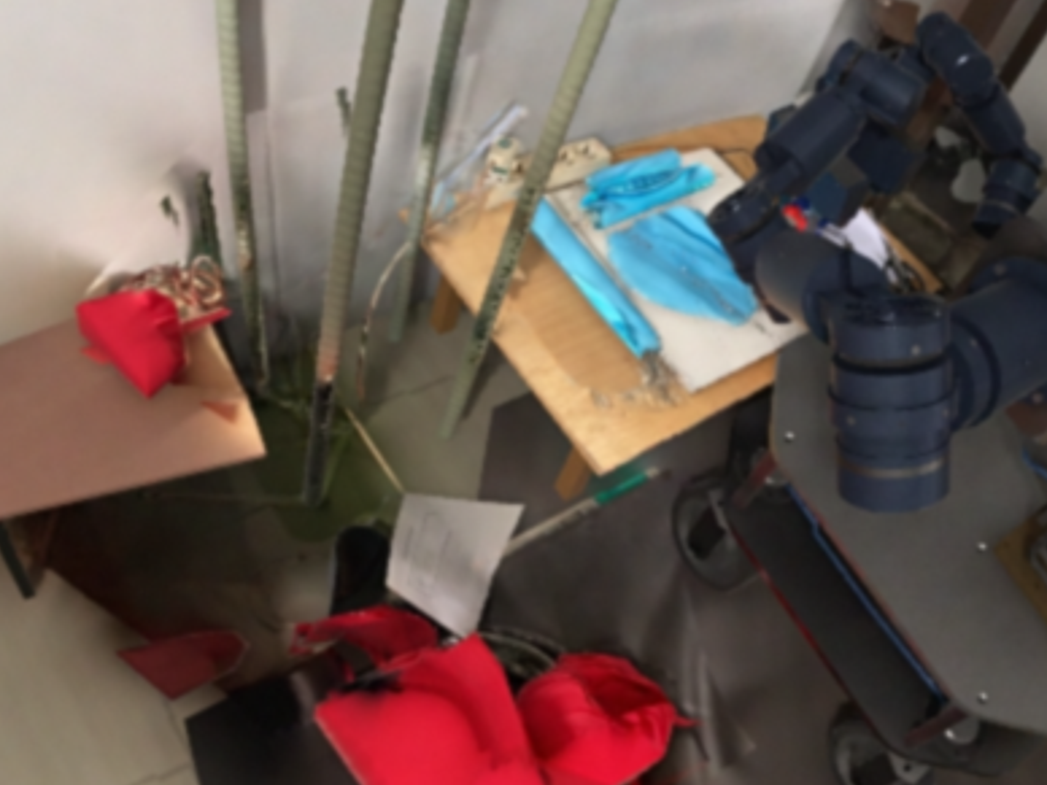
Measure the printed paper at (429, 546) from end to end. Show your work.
Actual span ≈ 14.9 cm
Edges: (394, 533), (493, 571)
Apparent span = √((493 − 394)² + (571 − 533)²) = 106 px
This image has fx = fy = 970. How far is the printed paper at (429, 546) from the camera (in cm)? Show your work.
Distance from the camera = focal length × actual span ÷ apparent span = 970 × 14.9 ÷ 106 = 136.3 cm
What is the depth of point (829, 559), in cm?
116.1
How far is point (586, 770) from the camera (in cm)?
107.7
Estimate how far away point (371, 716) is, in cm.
106.1
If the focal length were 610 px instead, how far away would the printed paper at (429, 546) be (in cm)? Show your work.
Distance from the camera = focal length × actual span ÷ apparent span = 610 × 14.9 ÷ 106 = 85.7 cm
